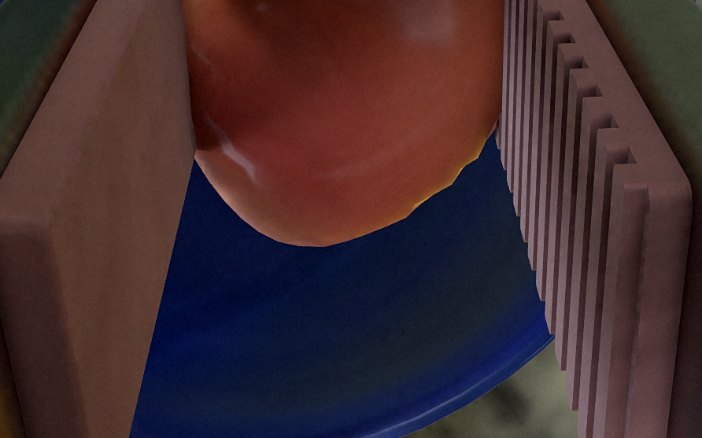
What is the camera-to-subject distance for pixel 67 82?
0.068 metres

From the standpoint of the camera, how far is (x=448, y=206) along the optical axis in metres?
0.189

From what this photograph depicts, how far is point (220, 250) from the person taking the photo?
18.9 cm

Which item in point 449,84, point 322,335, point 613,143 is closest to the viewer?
point 613,143

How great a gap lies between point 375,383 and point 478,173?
0.134 feet

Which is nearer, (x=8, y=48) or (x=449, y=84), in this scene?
(x=8, y=48)

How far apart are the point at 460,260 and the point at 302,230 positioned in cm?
8.3

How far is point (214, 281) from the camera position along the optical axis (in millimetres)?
188

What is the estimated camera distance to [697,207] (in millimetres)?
53

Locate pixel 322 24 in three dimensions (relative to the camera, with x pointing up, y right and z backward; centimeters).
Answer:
(1.7, -0.2, -10.1)

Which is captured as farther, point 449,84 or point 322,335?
point 322,335

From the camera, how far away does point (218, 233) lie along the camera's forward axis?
189 mm

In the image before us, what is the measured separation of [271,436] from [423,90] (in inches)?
2.06

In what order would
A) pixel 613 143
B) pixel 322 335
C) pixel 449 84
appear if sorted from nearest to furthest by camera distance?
pixel 613 143 → pixel 449 84 → pixel 322 335

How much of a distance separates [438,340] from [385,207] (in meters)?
0.072

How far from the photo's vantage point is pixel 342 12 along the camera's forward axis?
0.100m

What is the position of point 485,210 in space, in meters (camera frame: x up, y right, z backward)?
(0.001, 0.021, -0.187)

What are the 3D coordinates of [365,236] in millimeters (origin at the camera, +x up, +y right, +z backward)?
(-3, 2, -189)

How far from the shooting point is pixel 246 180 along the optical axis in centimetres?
10.3

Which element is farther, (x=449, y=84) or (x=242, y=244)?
(x=242, y=244)

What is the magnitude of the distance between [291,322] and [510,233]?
0.120 ft

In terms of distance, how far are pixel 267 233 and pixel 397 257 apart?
8.0 centimetres

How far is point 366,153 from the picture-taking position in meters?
0.101
